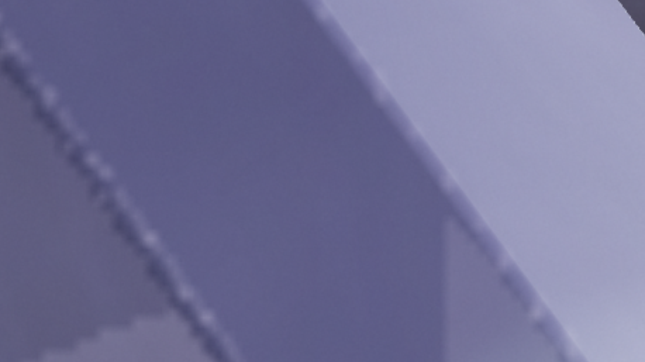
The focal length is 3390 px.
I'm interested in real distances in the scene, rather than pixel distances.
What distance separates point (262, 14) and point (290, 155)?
20 millimetres

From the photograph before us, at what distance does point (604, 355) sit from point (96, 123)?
75mm

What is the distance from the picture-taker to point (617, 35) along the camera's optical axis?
558 millimetres

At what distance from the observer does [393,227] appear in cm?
45.2

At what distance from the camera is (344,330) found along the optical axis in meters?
0.45

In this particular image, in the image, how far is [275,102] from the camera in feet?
1.50

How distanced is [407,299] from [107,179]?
4.4cm

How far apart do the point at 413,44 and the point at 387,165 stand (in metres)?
0.03

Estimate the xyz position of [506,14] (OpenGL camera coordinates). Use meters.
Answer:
(0.028, 0.025, -0.519)

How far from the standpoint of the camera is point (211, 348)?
454 mm

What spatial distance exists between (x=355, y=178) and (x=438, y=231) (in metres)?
0.01

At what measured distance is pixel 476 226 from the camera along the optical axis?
45.1 centimetres

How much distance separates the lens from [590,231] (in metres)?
0.48

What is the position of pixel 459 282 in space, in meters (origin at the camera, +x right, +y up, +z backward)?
(0.018, -0.013, -0.450)

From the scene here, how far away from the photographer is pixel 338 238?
0.45 metres

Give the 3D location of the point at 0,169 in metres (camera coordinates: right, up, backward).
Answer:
(-0.044, 0.002, -0.469)

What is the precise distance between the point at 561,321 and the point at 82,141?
2.73 inches

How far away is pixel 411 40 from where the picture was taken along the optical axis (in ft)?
1.57
